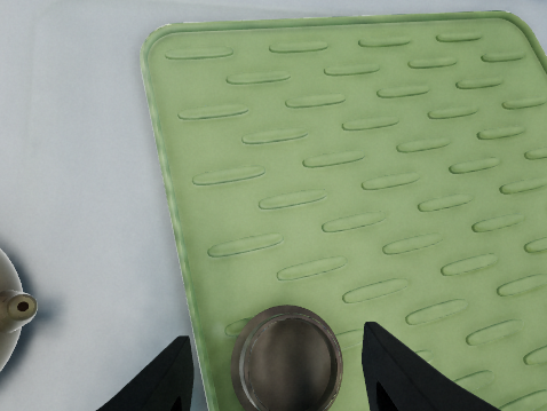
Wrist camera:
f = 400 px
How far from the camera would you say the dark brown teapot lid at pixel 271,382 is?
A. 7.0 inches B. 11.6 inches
A. 7.0 inches
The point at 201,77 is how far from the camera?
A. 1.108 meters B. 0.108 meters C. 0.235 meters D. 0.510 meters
C. 0.235 meters
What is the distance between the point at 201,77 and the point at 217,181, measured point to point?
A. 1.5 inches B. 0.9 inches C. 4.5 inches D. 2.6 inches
D. 2.6 inches
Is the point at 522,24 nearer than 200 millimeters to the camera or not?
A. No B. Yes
A. No
